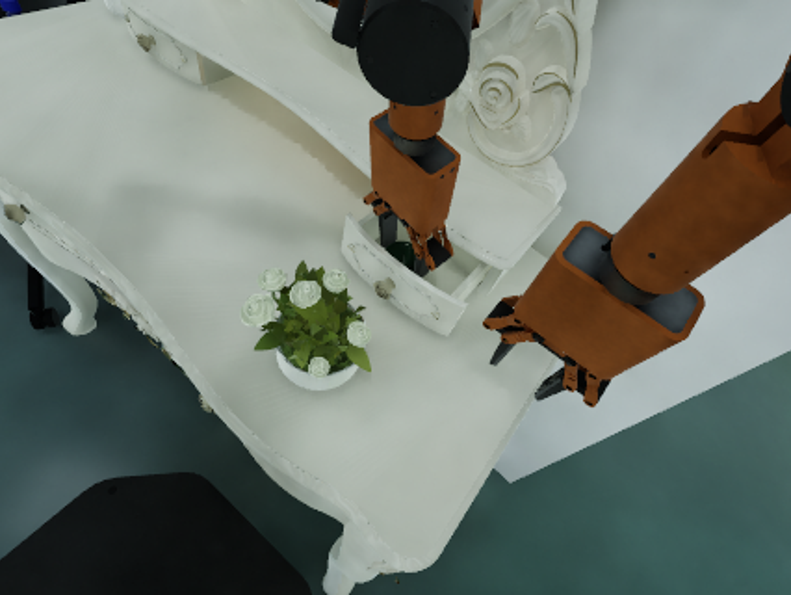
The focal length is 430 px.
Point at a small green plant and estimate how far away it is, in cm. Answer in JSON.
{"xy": [322, 317], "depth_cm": 38.6}
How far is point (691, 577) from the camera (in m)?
1.175
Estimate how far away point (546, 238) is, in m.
0.678
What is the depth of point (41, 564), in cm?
60.4
